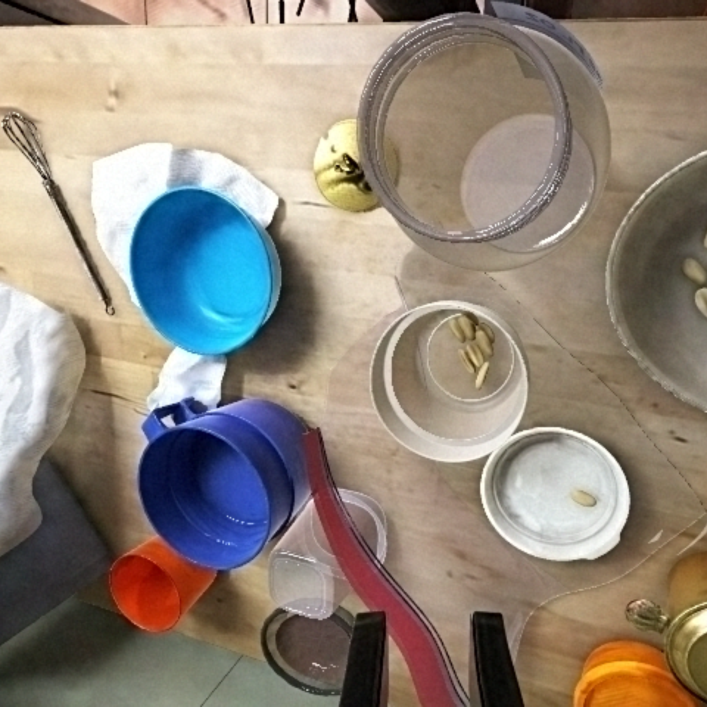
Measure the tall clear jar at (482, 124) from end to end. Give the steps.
Actual span: about 8.0 cm
Edges: (453, 13), (520, 267)
Apparent span = sqrt((520 - 453)^2 + (267 - 13)^2) = 263 px
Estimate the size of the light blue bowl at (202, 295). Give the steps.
Actual span: about 11.7 cm
Edges: (143, 210), (260, 328)
Apparent span = sqrt((260 - 143)^2 + (328 - 210)^2) = 166 px
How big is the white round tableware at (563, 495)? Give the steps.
Actual span: about 9.7 cm
Edges: (483, 469), (627, 517)
Apparent span = sqrt((627 - 483)^2 + (517 - 469)^2) = 152 px
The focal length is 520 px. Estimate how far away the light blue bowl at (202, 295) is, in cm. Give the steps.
Distance from the camera = focal length * actual span / apparent span = 520 * 11.7 / 166 = 36.7 cm
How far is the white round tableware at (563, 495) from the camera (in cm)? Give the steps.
Distance from the camera = focal length * actual span / apparent span = 520 * 9.7 / 152 = 33.2 cm
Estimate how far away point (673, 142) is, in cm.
29.6
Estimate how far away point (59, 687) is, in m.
0.461
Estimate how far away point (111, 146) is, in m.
0.404
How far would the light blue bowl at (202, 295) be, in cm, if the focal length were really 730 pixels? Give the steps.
Distance from the camera = focal length * actual span / apparent span = 730 * 11.7 / 166 = 51.5 cm
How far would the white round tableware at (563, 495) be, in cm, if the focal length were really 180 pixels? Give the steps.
Distance from the camera = focal length * actual span / apparent span = 180 * 9.7 / 152 = 11.5 cm
